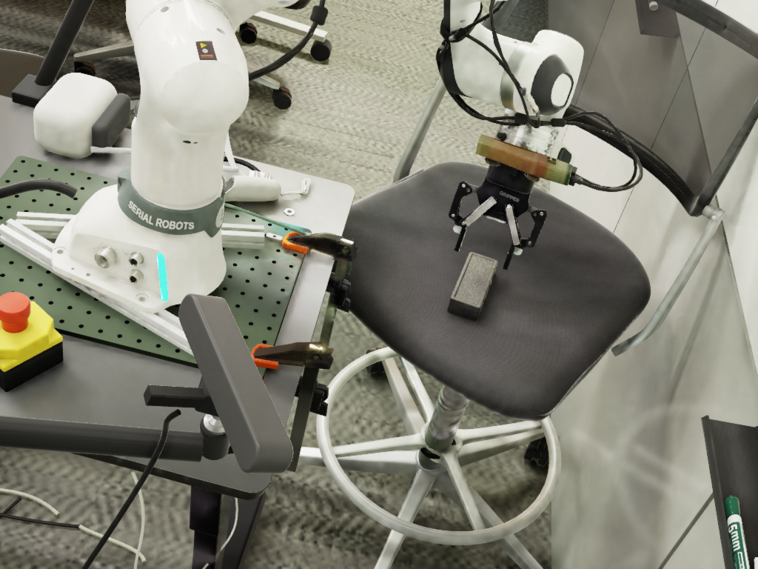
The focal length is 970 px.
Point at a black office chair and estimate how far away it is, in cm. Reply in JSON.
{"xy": [560, 344], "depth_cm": 147.9}
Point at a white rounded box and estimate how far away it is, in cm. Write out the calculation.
Location: (82, 121)
Edge pixels: (34, 109), (128, 123)
Apparent size = √((128 - 34)² + (123 - 109)²) = 95 px
Physical size ≈ 14.5 cm
Distance = focal length × physical size / apparent size = 970 × 14.5 / 95 = 148.1 cm
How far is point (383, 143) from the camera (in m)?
3.145
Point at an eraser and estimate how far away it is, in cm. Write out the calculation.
Location: (477, 284)
Edge pixels: (457, 280), (487, 292)
Apparent size = √((487 - 457)² + (292 - 280)²) = 32 px
Physical size ≈ 5.1 cm
Distance = focal length × physical size / apparent size = 970 × 5.1 / 32 = 154.6 cm
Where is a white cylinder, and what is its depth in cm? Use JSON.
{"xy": [256, 193], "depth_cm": 145.6}
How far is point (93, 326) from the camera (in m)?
1.227
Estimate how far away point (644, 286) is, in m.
1.622
